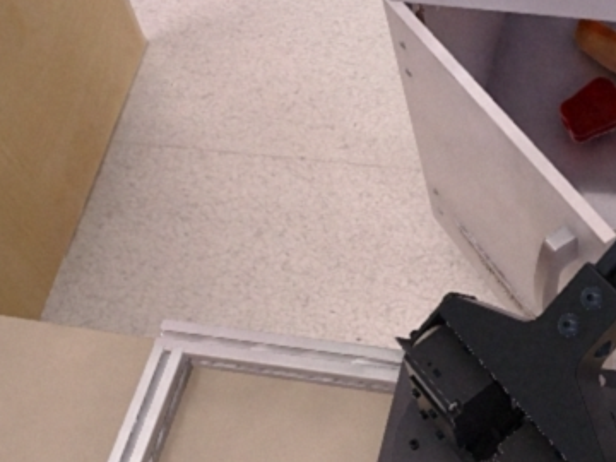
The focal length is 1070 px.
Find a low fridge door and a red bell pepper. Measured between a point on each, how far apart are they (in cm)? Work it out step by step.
Low fridge door: pixel (500, 182), depth ≈ 72.5 cm
Red bell pepper: pixel (603, 100), depth ≈ 94.6 cm
Difference across the image ≈ 12.8 cm
Depth difference = 94.6 − 72.5 = 22.1 cm
Total distance = √(difference across the image² + depth difference²) = √(12.8² + 22.1²) = 25.5 cm
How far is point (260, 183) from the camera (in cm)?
115.3
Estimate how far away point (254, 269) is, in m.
1.093
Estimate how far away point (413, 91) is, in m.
0.798
